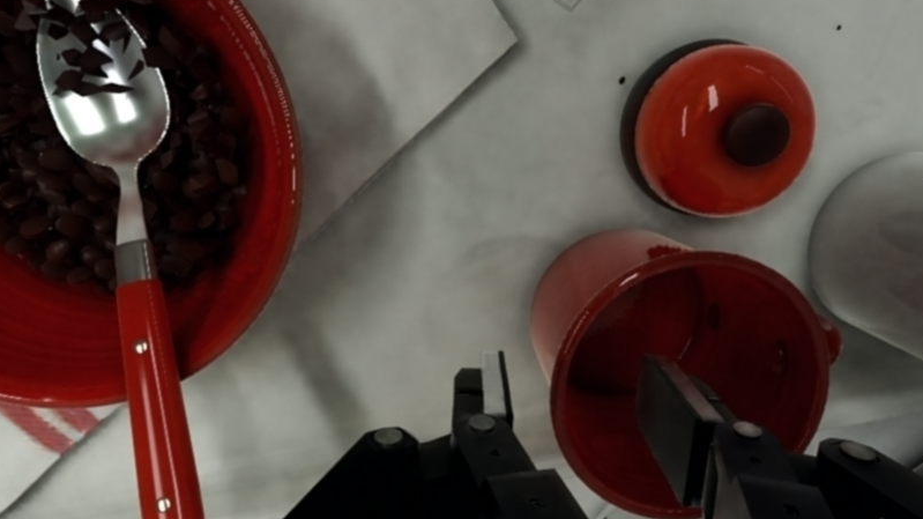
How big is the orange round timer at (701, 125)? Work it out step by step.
Actual size: about 7.0 cm
Opposite edges: (626, 101), (808, 159)
Apparent size = sqrt((808 - 626)^2 + (159 - 101)^2) = 191 px
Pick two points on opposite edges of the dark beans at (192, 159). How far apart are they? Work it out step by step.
Actual size: about 6.8 cm
Opposite edges: (187, 96), (202, 271)
Apparent size = sqrt((202 - 187)^2 + (271 - 96)^2) = 176 px
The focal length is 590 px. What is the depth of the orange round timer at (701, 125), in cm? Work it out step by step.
Depth = focal length * actual size / apparent size = 590 * 7.0 / 191 = 21.6 cm
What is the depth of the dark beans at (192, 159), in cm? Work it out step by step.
Depth = focal length * actual size / apparent size = 590 * 6.8 / 176 = 22.8 cm
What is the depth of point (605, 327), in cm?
26.5
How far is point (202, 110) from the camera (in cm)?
22.1
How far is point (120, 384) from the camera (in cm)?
20.1
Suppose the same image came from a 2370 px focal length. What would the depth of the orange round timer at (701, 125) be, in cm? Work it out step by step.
Depth = focal length * actual size / apparent size = 2370 * 7.0 / 191 = 86.9 cm
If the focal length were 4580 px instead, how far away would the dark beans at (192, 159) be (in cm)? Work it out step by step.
Depth = focal length * actual size / apparent size = 4580 * 6.8 / 176 = 177.0 cm
